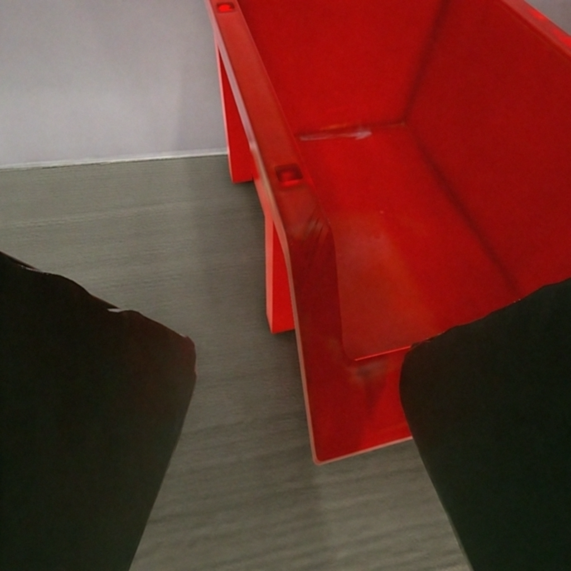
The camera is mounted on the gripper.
From the viewpoint of this photo, the surface at [552, 155] is 13.5 centimetres away.
Looking at the surface at [362, 508] and the surface at [62, 327], what sits nearer the lens is the surface at [62, 327].
Seen from the camera, the surface at [42, 83] lies at a depth of 19.9 centimetres.
Relative to the camera, the surface at [233, 182] sits at a depth of 19.5 centimetres.
The surface at [233, 182] and the surface at [552, 155] sit about 13.8 centimetres from each other.
